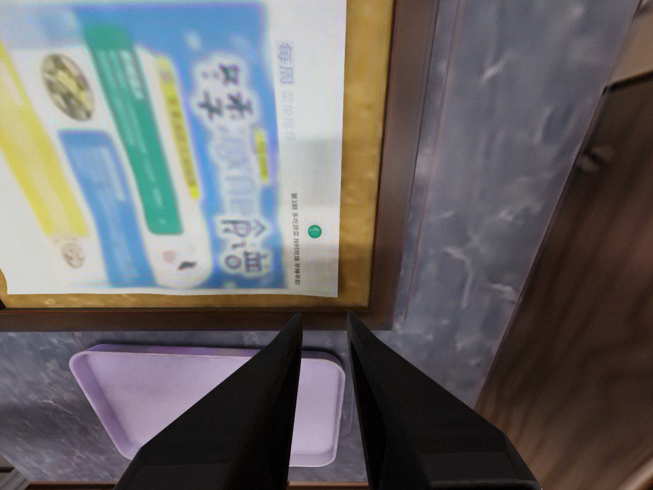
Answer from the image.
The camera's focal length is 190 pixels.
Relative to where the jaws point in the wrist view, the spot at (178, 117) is 11.5 centimetres up.
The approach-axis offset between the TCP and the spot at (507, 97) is 8.0 centimetres.
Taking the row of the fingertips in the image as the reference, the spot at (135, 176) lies above it.
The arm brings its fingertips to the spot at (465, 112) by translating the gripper 10.7 centimetres to the right, 12.1 centimetres up and 8.0 centimetres forward.
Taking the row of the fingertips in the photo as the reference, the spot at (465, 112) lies above it.
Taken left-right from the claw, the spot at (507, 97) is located 13.6 centimetres to the right.
